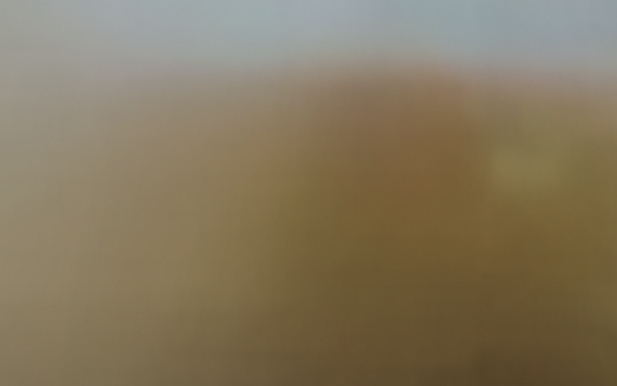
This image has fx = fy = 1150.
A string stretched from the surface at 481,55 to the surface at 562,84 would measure 1 cm.
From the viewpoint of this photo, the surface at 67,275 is 11 cm away.
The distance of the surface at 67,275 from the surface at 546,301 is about 5 cm.
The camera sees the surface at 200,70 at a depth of 12 cm.
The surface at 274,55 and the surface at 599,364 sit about 5 cm from each other.
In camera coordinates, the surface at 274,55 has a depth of 12 cm.
